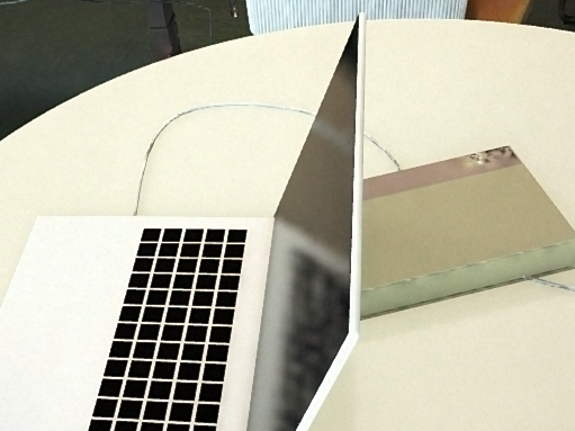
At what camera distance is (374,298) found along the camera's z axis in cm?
75.7

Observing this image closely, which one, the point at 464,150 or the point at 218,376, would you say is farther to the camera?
the point at 464,150

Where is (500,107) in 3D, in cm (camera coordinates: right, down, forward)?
(19.6, -10.1, 95.7)

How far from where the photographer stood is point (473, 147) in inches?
35.96

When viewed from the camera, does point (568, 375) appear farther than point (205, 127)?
No

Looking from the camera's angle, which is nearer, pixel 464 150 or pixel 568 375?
pixel 568 375

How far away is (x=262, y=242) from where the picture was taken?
0.818 m

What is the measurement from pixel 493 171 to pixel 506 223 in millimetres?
63

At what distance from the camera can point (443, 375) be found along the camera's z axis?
2.369ft

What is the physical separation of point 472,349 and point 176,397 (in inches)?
8.32

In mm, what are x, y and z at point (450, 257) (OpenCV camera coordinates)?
(119, 30, 765)

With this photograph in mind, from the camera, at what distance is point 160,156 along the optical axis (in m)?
0.940

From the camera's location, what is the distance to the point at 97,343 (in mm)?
748

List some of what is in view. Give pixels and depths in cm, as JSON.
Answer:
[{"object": "laptop", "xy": [251, 337], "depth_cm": 74.2}, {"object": "green book", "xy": [468, 215], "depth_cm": 79.9}]

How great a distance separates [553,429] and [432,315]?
122 millimetres

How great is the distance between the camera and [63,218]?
0.859 meters

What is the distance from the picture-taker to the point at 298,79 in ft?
3.352

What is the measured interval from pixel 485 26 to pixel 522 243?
14.57 inches
